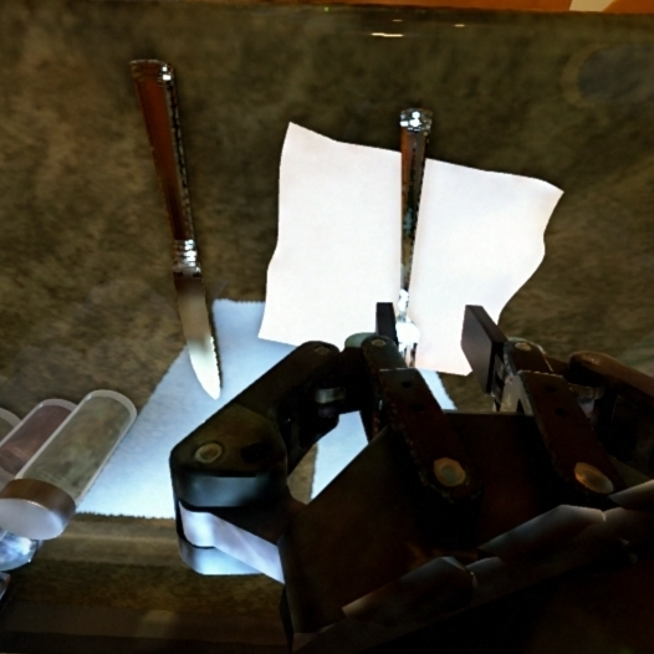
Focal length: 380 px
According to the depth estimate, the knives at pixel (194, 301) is 0.261 m from the camera.
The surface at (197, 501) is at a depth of 0.081 m.
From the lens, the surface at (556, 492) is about 0.071 m away.
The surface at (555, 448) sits 0.075 m from the camera.
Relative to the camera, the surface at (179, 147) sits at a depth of 0.199 m.
